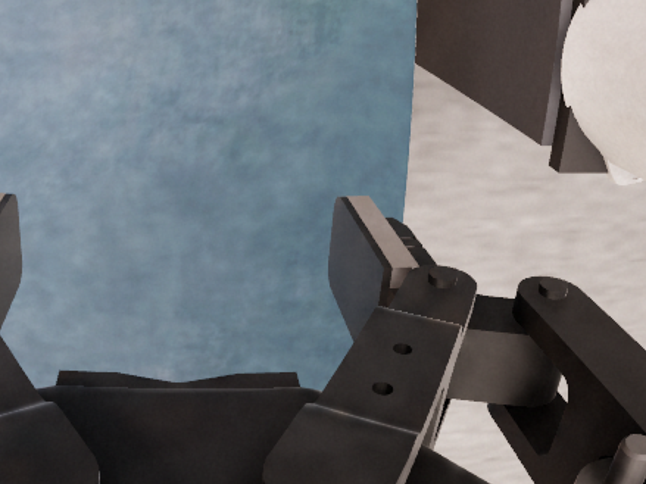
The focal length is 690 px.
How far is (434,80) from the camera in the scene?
4.004 ft

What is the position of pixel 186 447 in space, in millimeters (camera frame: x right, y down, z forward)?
(-14, 23, 74)

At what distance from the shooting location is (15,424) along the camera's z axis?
61mm

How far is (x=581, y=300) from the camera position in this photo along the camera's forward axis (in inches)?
4.34

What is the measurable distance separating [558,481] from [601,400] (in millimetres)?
17

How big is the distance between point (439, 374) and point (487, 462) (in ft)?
5.733

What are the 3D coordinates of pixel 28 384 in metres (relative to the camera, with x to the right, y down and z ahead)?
(-0.031, 0.017, 0.070)

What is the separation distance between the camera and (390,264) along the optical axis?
4.76 inches

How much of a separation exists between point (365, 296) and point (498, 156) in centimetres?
124.0

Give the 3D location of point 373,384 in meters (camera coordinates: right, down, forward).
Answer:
(0.006, 0.016, 0.079)

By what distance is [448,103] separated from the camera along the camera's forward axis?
4.085 feet

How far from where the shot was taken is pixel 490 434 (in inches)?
64.68

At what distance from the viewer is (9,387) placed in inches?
2.73

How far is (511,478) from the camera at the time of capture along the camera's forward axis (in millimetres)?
1739

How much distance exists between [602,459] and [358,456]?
0.042 meters

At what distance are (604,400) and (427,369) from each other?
2.8 cm

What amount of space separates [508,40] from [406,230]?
451 millimetres

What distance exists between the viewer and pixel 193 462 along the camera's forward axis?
72mm
